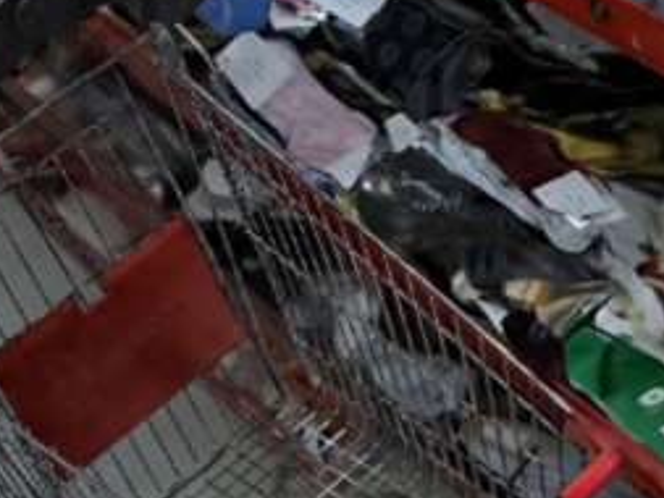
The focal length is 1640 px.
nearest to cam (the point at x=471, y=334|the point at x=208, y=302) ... the point at x=471, y=334
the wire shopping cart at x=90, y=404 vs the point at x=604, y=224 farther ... the wire shopping cart at x=90, y=404
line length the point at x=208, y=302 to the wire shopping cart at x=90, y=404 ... 0.17 m
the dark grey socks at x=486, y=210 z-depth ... 1.49 m
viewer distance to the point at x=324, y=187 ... 1.60 m
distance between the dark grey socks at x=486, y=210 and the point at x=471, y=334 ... 0.11 m
